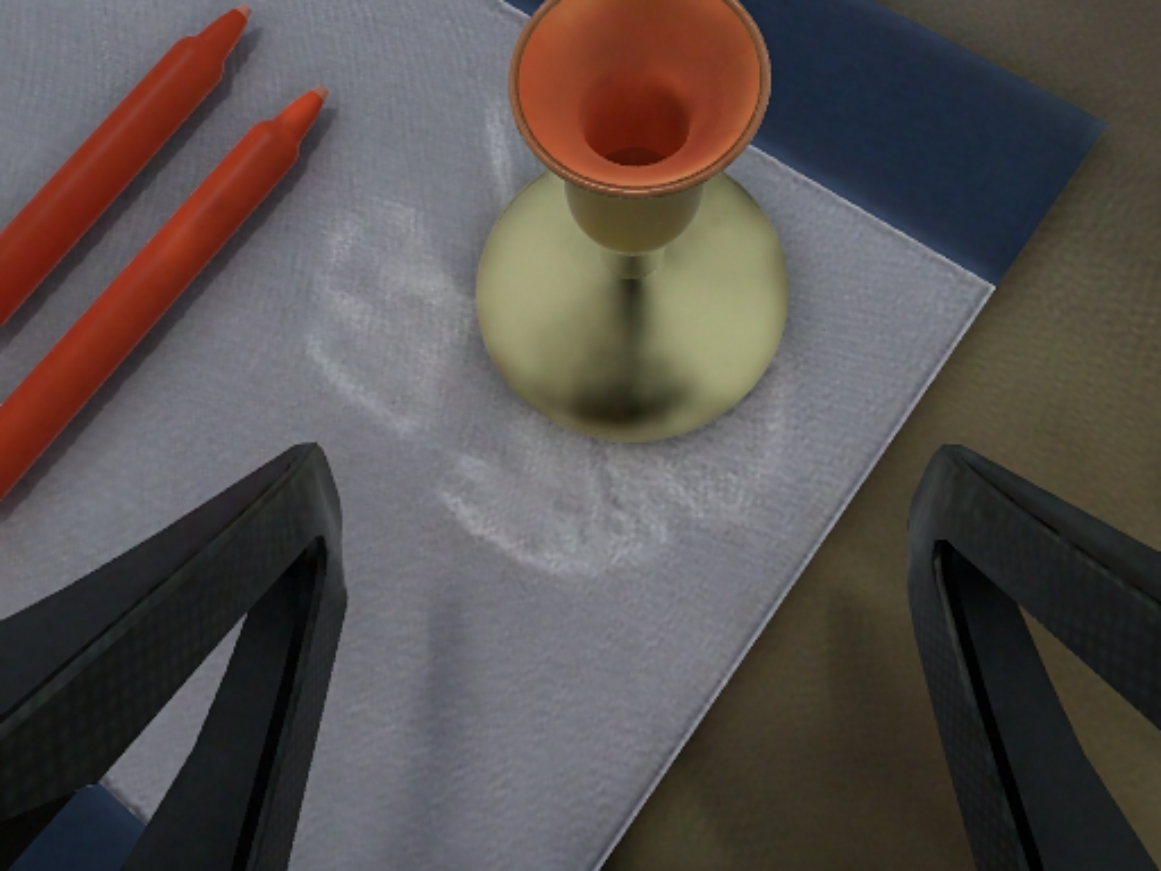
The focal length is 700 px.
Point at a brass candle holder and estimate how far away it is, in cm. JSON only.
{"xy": [663, 243], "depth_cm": 11.6}
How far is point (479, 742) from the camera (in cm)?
14.5
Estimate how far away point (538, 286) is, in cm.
15.0
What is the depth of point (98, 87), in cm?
18.1
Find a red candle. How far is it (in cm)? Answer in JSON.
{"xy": [255, 171], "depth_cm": 16.3}
